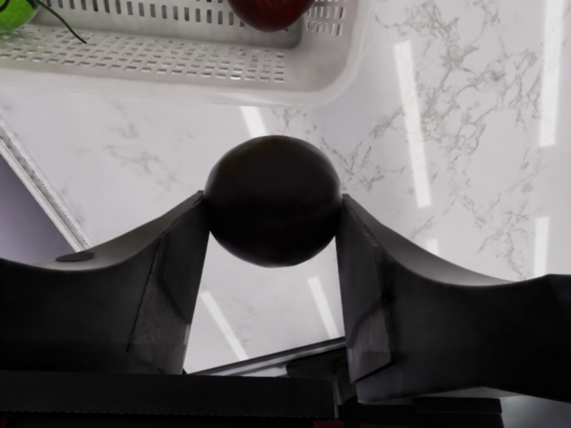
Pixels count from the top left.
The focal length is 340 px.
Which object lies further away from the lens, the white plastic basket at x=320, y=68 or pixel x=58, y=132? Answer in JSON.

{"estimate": "pixel x=58, y=132"}

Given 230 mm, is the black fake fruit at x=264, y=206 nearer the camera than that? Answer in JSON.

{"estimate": true}

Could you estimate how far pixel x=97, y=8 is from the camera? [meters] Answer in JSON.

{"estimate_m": 0.298}

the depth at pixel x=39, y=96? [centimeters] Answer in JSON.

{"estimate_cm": 33.2}

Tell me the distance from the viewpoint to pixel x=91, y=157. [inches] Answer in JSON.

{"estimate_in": 14.3}

